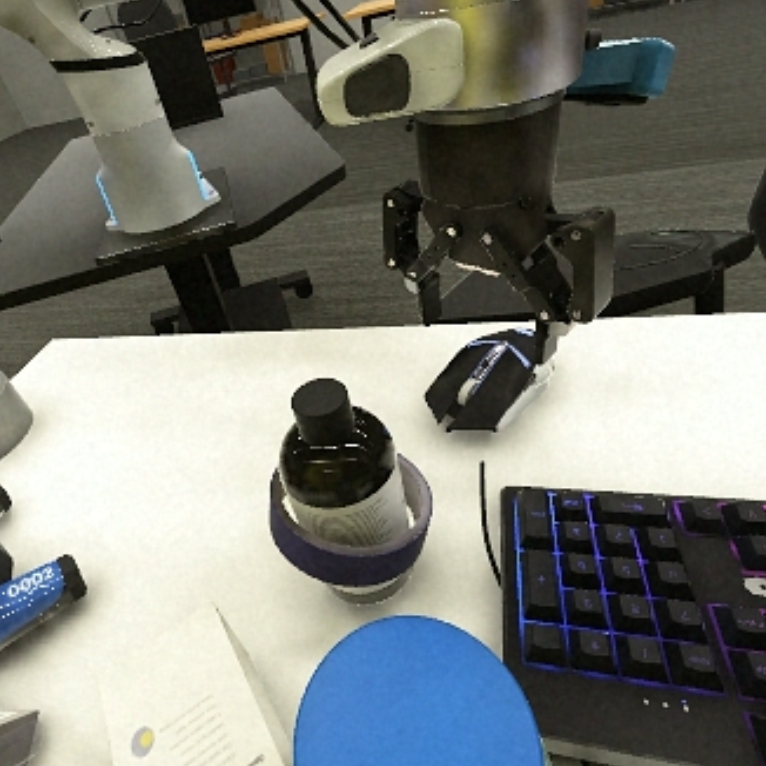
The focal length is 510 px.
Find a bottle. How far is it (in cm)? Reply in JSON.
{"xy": [363, 551], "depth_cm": 23.8}
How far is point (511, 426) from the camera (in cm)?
36.8
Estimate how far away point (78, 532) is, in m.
0.376
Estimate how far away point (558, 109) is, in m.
0.257
